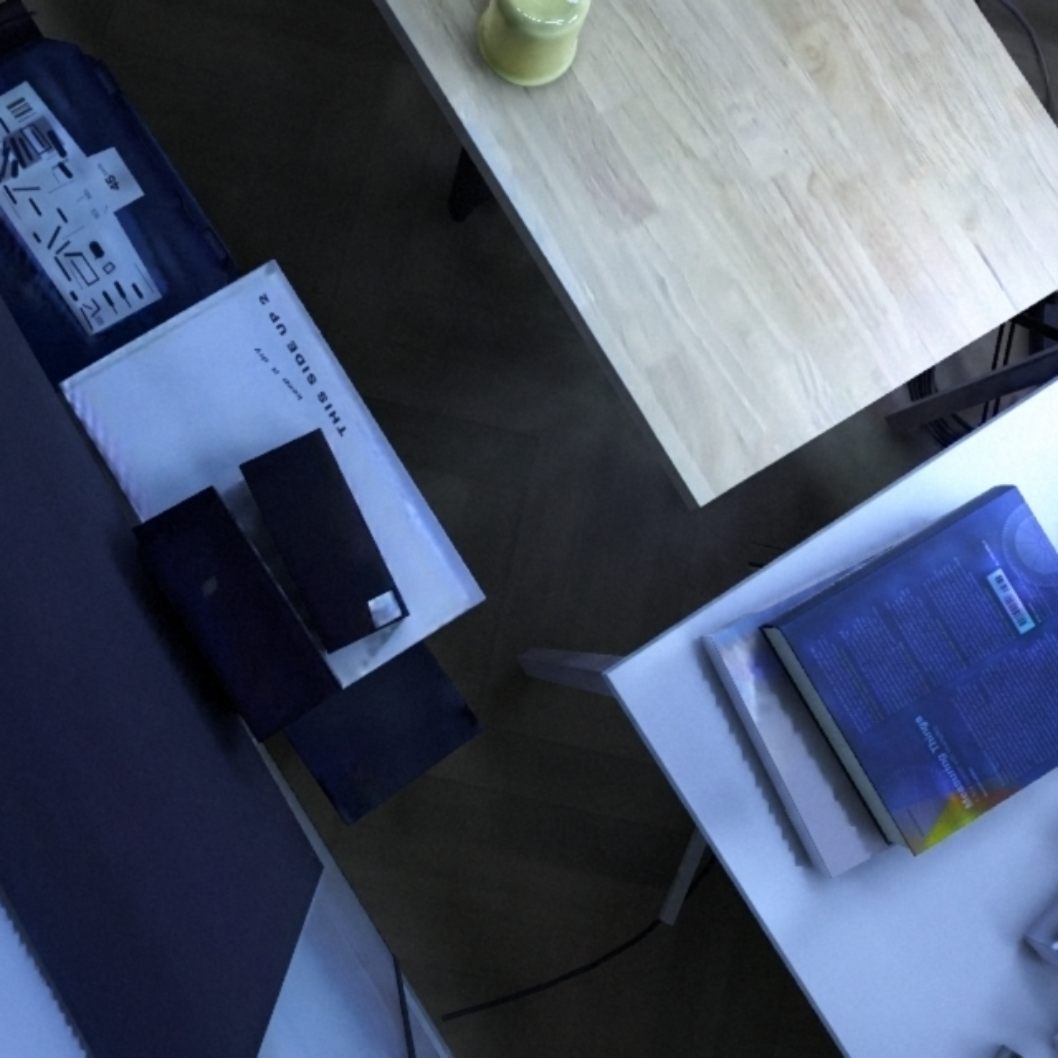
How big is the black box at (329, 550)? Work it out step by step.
Physical span ≈ 20.2 cm
Opposite edges: (279, 446), (369, 634)
Span in the image = √((369 − 279)² + (634 − 446)²) = 208 px
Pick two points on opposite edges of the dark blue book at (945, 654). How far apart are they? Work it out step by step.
Physical span ≈ 22.0 cm
Opposite edges: (884, 551), (1025, 786)
Span in the image = √((1025 − 884)² + (786 − 551)²) = 274 px
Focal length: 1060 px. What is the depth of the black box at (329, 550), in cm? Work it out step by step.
Distance = focal length × physical span / span in the image = 1060 × 20.2 / 208 = 102.9 cm
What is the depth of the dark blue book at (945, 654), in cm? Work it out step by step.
Distance = focal length × physical span / span in the image = 1060 × 22.0 / 274 = 85.1 cm
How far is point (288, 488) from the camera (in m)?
1.02
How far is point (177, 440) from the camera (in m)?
1.10
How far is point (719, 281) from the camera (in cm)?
100.4
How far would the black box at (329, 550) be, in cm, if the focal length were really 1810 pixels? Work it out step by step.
Distance = focal length × physical span / span in the image = 1810 × 20.2 / 208 = 175.8 cm
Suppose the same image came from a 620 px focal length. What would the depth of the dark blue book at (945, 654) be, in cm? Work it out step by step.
Distance = focal length × physical span / span in the image = 620 × 22.0 / 274 = 49.8 cm
